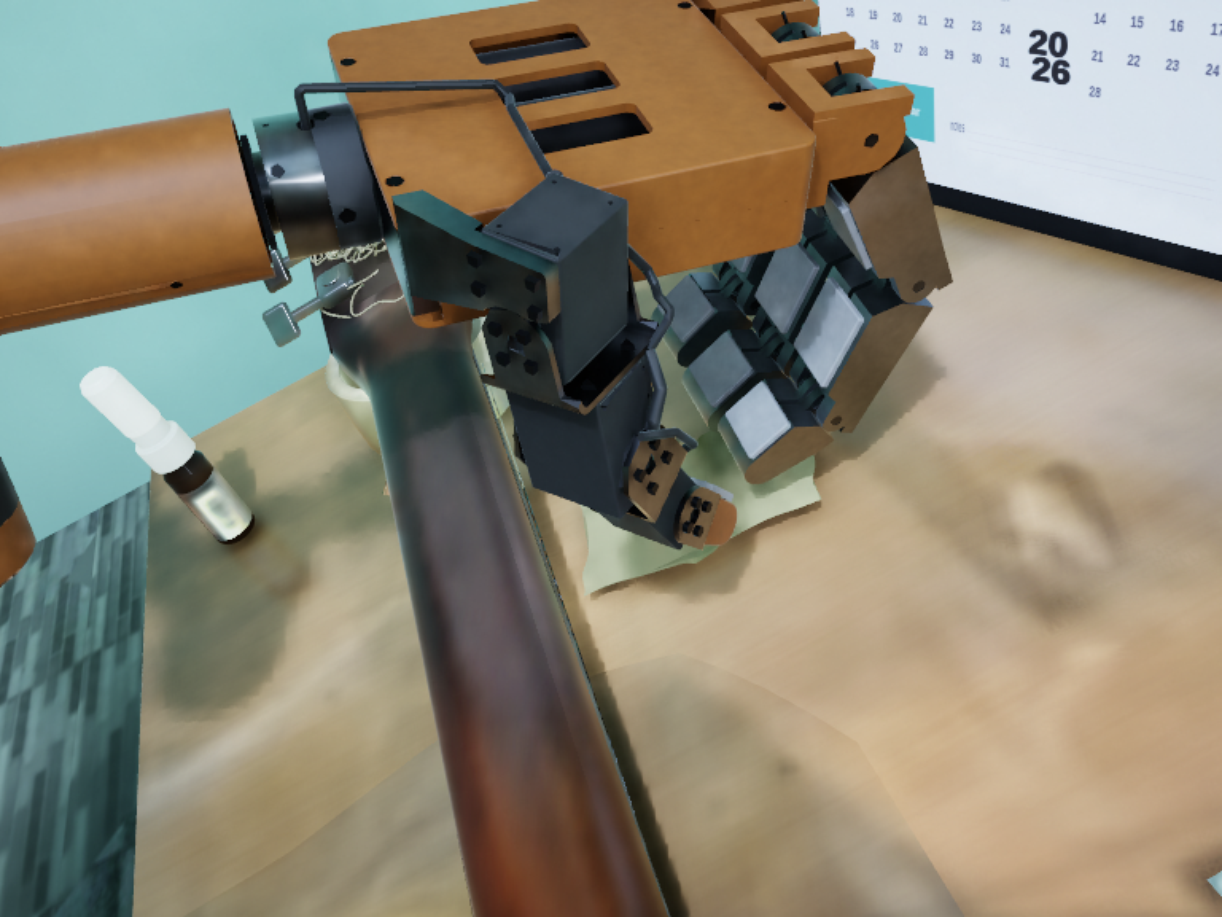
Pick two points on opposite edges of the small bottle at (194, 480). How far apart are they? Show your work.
True size ≈ 2.3 cm
Opposite edges: (178, 496), (212, 464)
Apparent size = √((212 − 178)² + (496 − 464)²) = 47 px
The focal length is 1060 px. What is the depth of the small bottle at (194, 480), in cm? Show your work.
Depth = focal length × true size ÷ apparent size = 1060 × 2.3 ÷ 47 = 51.9 cm
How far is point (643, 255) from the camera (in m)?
0.310
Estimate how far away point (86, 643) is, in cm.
172.8
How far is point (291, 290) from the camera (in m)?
1.875
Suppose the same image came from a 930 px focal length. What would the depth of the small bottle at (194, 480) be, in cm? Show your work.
Depth = focal length × true size ÷ apparent size = 930 × 2.3 ÷ 47 = 45.5 cm
